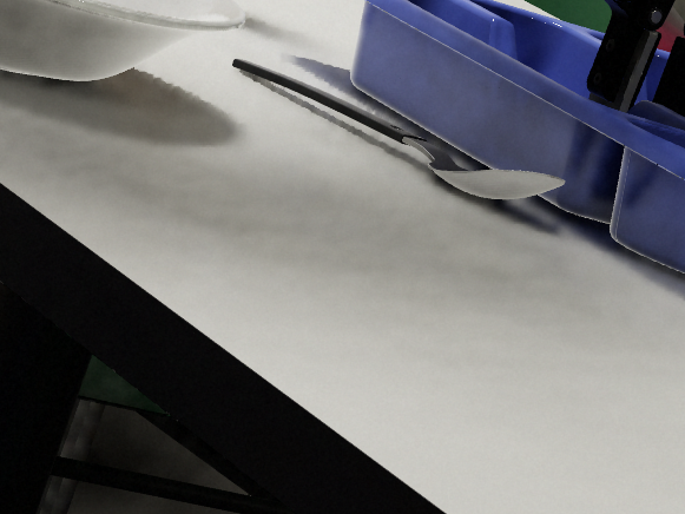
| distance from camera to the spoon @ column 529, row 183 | 1.7 meters. |
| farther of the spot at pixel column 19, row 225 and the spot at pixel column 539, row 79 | The spot at pixel column 539, row 79. |
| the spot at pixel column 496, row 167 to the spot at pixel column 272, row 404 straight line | 0.6 meters. |
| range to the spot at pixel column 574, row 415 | 1.4 meters. |
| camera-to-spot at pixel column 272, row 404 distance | 1.3 meters. |
